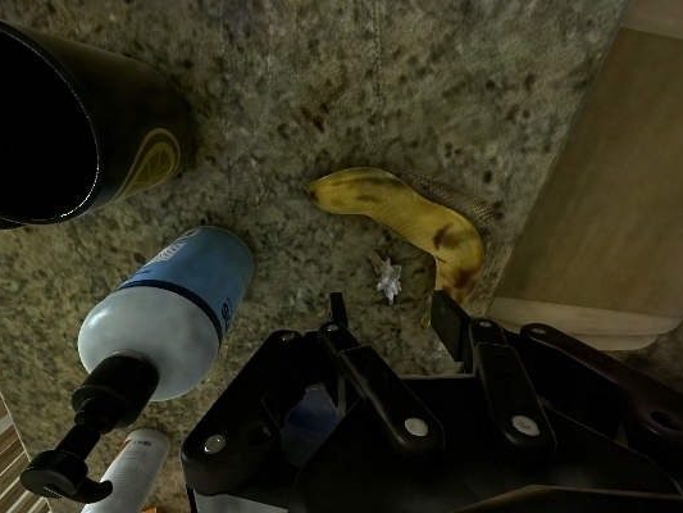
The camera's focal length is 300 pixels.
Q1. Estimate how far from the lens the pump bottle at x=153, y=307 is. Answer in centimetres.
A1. 14.0 centimetres

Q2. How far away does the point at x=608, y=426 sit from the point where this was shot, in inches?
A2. 4.0 inches

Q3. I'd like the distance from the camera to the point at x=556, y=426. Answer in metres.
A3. 0.078 metres

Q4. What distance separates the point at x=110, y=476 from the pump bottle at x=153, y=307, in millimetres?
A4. 290 millimetres

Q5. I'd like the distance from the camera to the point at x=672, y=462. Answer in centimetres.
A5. 7.5 centimetres

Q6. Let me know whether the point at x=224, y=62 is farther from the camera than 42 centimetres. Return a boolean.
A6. false

